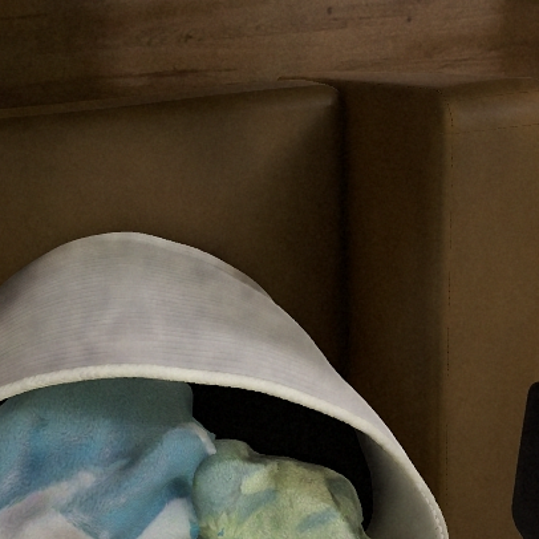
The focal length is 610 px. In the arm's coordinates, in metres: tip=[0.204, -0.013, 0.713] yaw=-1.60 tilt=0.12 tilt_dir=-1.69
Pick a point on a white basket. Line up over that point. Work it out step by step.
White basket: pixel (113, 329)
Where the gripper would land: (147, 109)
Offset right in the image: about -0.030 m
Offset up in the image: about -0.127 m
Image right, in the arm's axes = (cos(yaw), sin(yaw)) = (cos(-1.60), sin(-1.60)) = (-0.029, -1.000)
Image up, in the arm's axes = (-sin(yaw), cos(yaw)) = (1.000, -0.029)
Move = offset right * image right + offset up * image up = -0.030 * (-0.029, -1.000) + (-0.127) * (1.000, -0.029) = (-0.126, 0.034) m
Target = tip + move = (0.204, -0.013) + (-0.126, 0.034) = (0.078, 0.021) m
Length of the move = sqrt((-0.126)^2 + 0.034^2) = 0.131 m
Lined up before the move (within 0.02 m)? 0.131 >= 0.02, so no
